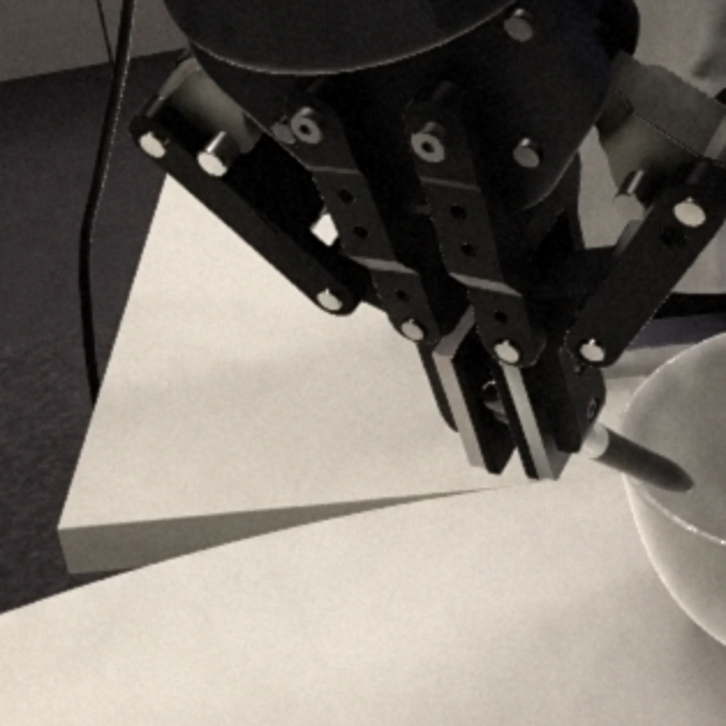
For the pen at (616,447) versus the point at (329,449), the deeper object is the point at (329,449).
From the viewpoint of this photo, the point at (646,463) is 45 centimetres away.
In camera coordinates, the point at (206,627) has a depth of 69 centimetres.
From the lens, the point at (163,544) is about 77 centimetres away.
